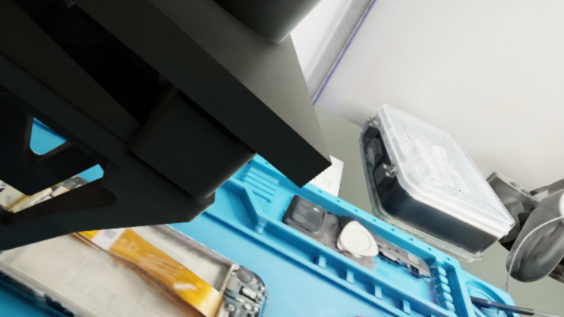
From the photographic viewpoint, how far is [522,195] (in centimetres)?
42.8

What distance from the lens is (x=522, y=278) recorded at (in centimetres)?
35.3

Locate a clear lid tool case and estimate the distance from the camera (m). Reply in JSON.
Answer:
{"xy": [415, 196], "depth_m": 0.321}

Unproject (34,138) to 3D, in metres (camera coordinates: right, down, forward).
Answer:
(-0.150, -0.014, 0.218)

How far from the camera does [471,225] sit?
0.332 metres

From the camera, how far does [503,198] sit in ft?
1.398

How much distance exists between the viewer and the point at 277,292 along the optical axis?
0.216 m

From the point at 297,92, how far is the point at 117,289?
138 mm

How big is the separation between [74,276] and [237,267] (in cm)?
8.3

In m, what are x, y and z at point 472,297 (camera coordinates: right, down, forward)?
(0.126, 0.096, 0.293)

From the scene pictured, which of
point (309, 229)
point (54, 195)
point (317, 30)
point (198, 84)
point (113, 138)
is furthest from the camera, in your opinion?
point (317, 30)

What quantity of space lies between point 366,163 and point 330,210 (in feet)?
0.344

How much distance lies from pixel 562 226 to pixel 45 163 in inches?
15.01

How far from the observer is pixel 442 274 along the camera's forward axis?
0.999ft

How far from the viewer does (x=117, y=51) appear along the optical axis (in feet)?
0.264

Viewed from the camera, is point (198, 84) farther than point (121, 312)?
No

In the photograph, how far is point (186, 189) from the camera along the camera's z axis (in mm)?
75
